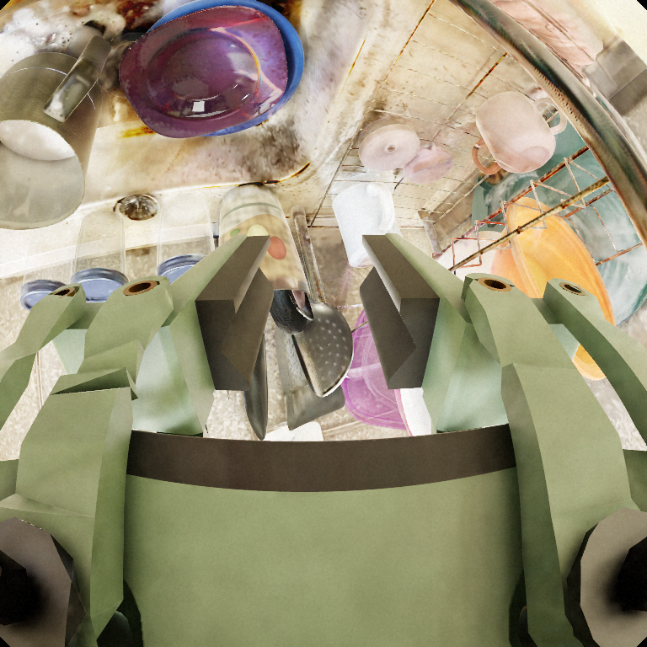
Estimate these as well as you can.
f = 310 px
Question: Which is farther out, pixel <248, 22> or the pink lid at <423, 172>? Reply in plain English.
Answer: the pink lid at <423, 172>

Question: Guess how far the purple bowl at <185, 94> is from the lens. Report lengths in mm. Reply in plain English.
Answer: 292 mm, roughly.

Question: Which is farther from the spot the photo was taken from, the skimmer at <322, 350> or pixel <390, 384>? Reply in plain English.
Answer: Farther: the skimmer at <322, 350>

Question: I'd like the distance from the camera to the pink cup at <502, 120>. Report lengths in mm. Reply in plain English.
Answer: Around 239 mm.

Question: distance from the pink lid at <423, 172> to the metal dish rack at <574, 95>? Report lengths in mm. Reply in plain English.
Answer: Around 313 mm, point to point.

Question: Which of pixel <389, 131> and the metal dish rack at <574, 95> is at the greater distance from the camera? Reply in plain English.
Answer: It would be pixel <389, 131>.

Question: How far is pixel <339, 27> from me, looking through this camera? Report lengths in mm. Reply in plain English.
Answer: Depth: 212 mm.

Question: Distance of pixel <182, 156> from camera < 500 mm?
Answer: Yes

